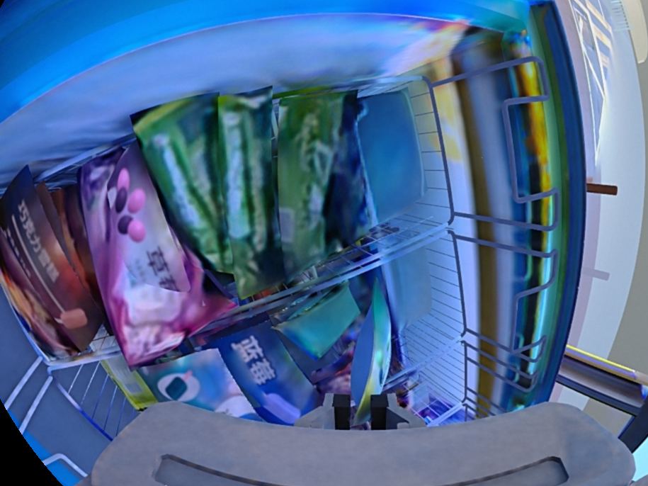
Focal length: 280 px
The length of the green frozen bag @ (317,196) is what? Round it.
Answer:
About 16 cm.
